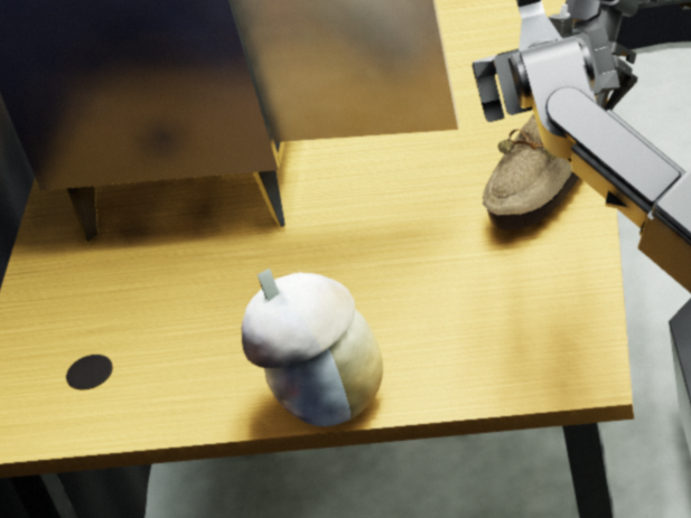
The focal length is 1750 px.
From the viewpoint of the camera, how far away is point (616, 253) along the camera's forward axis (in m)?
2.091

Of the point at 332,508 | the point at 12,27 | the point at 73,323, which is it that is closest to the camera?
the point at 12,27

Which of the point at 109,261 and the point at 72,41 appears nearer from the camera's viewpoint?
the point at 72,41

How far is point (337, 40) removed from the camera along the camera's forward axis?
6.728 ft

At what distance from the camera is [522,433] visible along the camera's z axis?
292.0 cm

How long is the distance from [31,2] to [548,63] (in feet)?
2.148

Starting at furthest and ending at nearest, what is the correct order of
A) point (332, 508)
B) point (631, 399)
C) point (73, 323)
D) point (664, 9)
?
point (664, 9)
point (332, 508)
point (73, 323)
point (631, 399)

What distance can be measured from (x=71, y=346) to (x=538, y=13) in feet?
2.422

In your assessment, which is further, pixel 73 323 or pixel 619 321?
pixel 73 323

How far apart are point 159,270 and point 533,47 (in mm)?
693

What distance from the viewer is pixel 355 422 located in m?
1.973

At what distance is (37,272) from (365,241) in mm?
441

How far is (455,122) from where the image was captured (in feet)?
6.921

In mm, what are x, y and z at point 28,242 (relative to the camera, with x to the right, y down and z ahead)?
(-426, -23, 2346)

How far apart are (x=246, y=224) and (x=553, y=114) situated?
67.5 centimetres

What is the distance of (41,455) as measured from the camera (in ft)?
6.683

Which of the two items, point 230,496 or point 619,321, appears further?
point 230,496

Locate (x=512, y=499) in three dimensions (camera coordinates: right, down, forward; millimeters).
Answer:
(269, 388, 2819)

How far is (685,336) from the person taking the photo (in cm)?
266.9

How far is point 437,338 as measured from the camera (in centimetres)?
204.6

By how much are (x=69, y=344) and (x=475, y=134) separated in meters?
0.600

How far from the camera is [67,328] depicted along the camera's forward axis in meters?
2.197

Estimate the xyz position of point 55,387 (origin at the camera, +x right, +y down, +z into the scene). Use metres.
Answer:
(-0.352, 0.156, 2.120)
